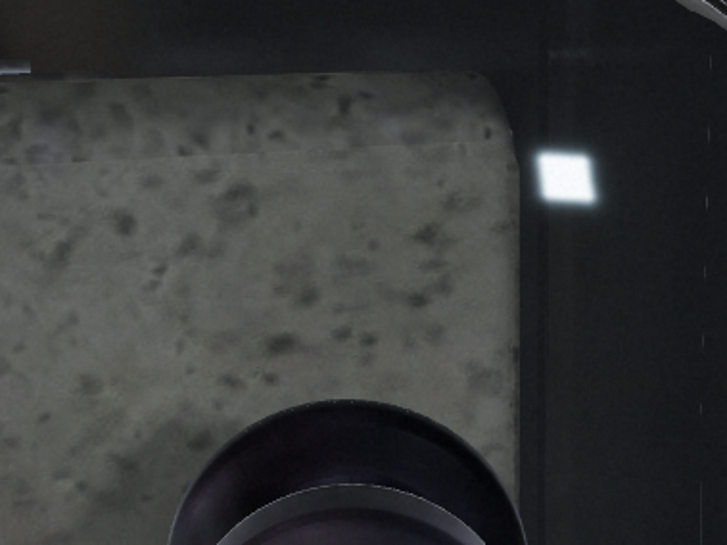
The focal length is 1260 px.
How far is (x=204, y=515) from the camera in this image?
165mm

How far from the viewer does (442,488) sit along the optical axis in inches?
6.45

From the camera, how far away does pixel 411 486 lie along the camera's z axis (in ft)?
0.535

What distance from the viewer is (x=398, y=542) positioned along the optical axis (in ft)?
0.453

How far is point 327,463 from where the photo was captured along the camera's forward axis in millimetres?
163

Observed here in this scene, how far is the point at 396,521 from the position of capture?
0.139m
